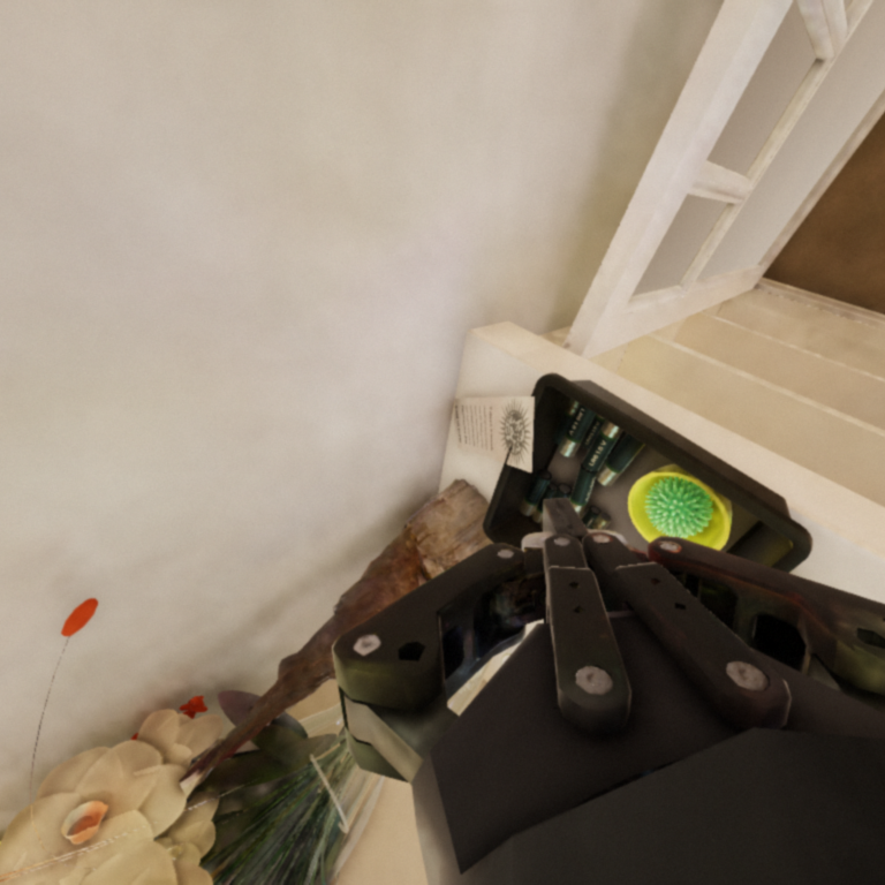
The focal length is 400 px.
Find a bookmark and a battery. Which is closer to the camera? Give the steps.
Bookmark: at (475, 432), depth ≈ 36.6 cm
Battery: at (614, 466), depth ≈ 28.6 cm
Compare the depths: 28.6 < 36.6
Closer: battery
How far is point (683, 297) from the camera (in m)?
0.562
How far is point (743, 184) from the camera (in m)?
0.447
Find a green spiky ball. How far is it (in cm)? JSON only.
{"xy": [674, 507], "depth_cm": 24.3}
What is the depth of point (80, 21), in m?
0.133
